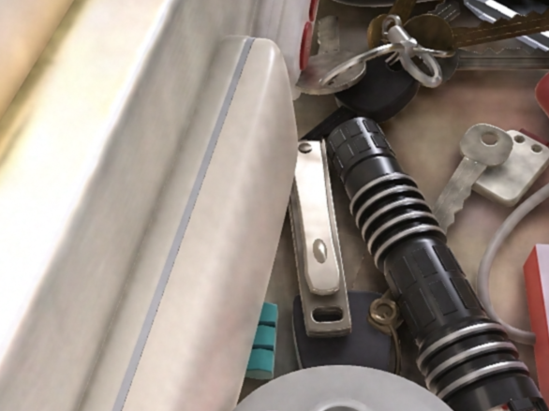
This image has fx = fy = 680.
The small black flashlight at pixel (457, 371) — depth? 16.0 cm
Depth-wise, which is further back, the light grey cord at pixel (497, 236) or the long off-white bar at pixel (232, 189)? the light grey cord
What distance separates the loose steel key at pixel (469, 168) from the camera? 21.1 cm
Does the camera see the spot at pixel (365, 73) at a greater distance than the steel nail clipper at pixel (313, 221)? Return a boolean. true
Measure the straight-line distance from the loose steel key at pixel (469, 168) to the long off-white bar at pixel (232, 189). 9.3 cm
